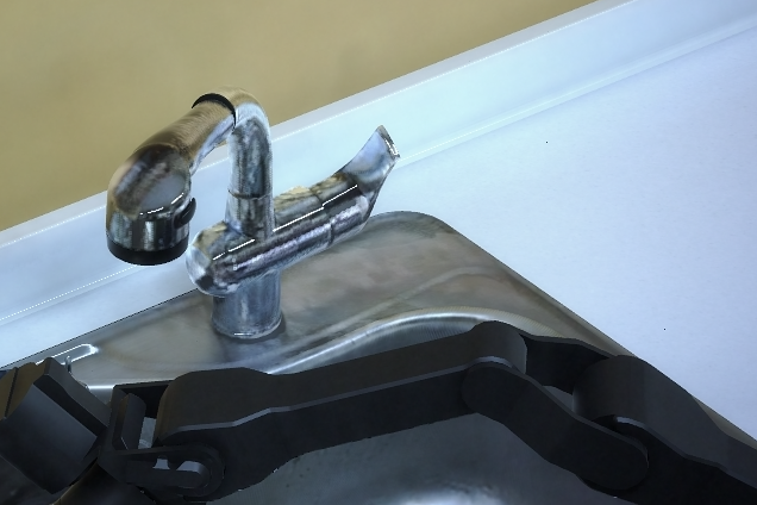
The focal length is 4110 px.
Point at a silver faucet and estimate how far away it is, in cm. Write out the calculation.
Pixel: (231, 256)
Endpoints: (211, 321), (295, 185)
Size in pixels = sqrt((295 - 211)^2 + (321 - 185)^2) = 160 px
True size ≈ 11.5 cm
Depth = focal length * true size / size in pixels = 4110 * 11.5 / 160 = 295.4 cm
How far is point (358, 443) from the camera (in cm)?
301.4
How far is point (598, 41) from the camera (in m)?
3.221
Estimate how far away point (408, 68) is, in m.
3.133
